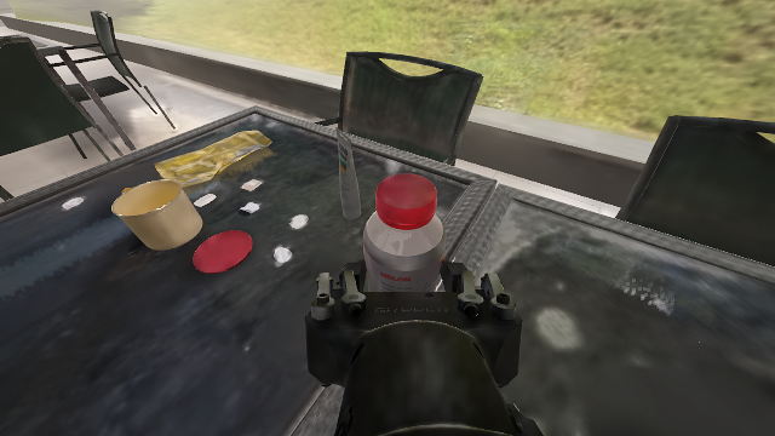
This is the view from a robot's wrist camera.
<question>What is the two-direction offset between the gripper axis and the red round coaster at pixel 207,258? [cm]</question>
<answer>30.4 to the left, then 6.0 down</answer>
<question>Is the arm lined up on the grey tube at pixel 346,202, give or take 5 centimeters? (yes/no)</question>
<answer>No.</answer>
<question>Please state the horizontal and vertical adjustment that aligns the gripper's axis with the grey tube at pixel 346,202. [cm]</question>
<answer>8.7 to the left, then 2.5 up</answer>
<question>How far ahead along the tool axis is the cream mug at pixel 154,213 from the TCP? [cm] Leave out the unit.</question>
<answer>17.0</answer>
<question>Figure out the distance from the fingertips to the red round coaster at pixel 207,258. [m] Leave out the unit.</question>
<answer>0.364</answer>
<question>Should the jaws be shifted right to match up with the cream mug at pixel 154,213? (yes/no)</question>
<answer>No.</answer>
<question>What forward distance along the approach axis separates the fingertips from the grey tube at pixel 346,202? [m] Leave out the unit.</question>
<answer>0.246</answer>
